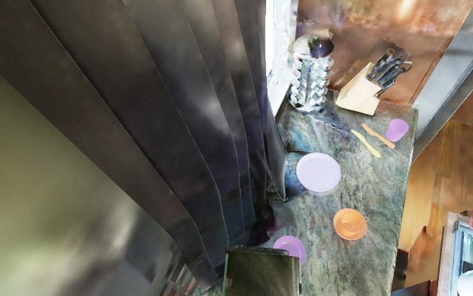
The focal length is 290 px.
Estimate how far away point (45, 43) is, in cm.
23.6
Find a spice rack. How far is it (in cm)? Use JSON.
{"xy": [322, 49], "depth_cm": 119.7}
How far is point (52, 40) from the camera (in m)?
0.24
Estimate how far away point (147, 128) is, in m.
0.43
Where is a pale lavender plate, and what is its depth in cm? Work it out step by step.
Pixel: (321, 166)
Edges: (296, 172), (340, 172)
Size in the image = 340 - 296 = 44 px
Physical size: about 18.5 cm
Depth = focal length * physical size / size in the image = 290 * 18.5 / 44 = 121.9 cm
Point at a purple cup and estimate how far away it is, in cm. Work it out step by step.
Pixel: (399, 126)
Edges: (389, 123), (402, 136)
Size in the image = sqrt((402 - 389)^2 + (136 - 123)^2) = 18 px
Physical size: about 8.0 cm
Depth = focal length * physical size / size in the image = 290 * 8.0 / 18 = 128.9 cm
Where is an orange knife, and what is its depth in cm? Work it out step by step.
Pixel: (371, 132)
Edges: (362, 125), (393, 147)
Size in the image = sqrt((393 - 362)^2 + (147 - 125)^2) = 38 px
Physical size: about 16.6 cm
Depth = focal length * physical size / size in the image = 290 * 16.6 / 38 = 126.7 cm
